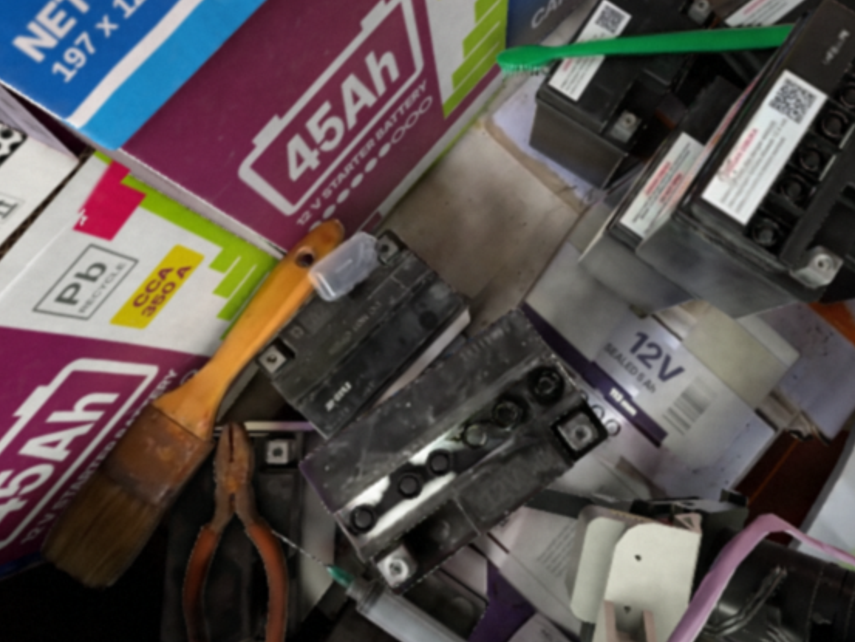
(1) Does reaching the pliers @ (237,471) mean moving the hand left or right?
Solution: Left.
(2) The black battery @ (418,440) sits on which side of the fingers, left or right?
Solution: Left.
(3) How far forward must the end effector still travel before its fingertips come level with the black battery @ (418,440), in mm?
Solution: Around 111 millimetres.
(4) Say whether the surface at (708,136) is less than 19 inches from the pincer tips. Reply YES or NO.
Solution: YES.
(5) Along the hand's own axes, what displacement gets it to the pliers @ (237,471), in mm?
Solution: 140 millimetres left; 97 millimetres down; 163 millimetres forward.
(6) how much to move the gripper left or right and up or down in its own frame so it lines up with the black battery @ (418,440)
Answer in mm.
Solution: 31 millimetres left; 39 millimetres down.
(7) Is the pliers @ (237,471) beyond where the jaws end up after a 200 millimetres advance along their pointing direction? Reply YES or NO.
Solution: NO.
